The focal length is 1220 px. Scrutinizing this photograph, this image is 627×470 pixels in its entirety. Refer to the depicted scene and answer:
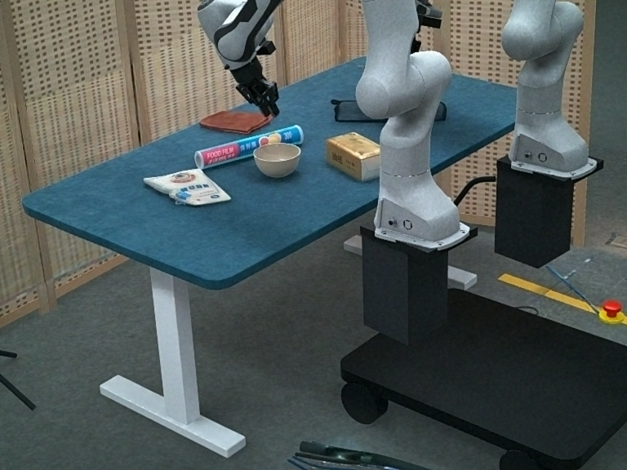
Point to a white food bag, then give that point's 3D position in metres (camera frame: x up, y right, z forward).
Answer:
(180, 180), at (0.134, -0.326, 2.990)

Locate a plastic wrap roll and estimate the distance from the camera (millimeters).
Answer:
(214, 157), 3112 millimeters

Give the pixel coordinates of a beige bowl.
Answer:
[272, 161]

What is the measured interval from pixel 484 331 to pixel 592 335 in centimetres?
28.3

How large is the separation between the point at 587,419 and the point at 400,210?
70.6 centimetres

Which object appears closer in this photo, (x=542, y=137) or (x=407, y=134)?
(x=407, y=134)

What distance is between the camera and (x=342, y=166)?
3069mm

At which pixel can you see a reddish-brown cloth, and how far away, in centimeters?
(234, 123), 336.3 centimeters

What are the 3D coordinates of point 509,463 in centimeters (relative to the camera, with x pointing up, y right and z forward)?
(-53.5, 45.8, 285.0)

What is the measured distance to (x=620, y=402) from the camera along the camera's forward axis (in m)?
2.941

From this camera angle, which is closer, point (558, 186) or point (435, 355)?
point (558, 186)

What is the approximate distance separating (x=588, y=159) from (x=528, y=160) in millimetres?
148

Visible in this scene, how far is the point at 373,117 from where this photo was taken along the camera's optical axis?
2558 millimetres

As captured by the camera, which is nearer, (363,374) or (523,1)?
(523,1)

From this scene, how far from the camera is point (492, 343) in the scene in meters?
3.206

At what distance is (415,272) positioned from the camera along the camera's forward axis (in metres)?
2.732

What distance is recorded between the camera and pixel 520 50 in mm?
2843

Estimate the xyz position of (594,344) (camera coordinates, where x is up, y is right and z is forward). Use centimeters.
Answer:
(-28.7, 73.6, 318.1)

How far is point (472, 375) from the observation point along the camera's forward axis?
3.071 meters

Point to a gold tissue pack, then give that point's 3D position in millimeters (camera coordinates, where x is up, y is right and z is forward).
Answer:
(346, 154), at (201, 83, 3037)

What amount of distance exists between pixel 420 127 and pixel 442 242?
0.256m

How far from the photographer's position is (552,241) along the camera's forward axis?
311.6 centimetres
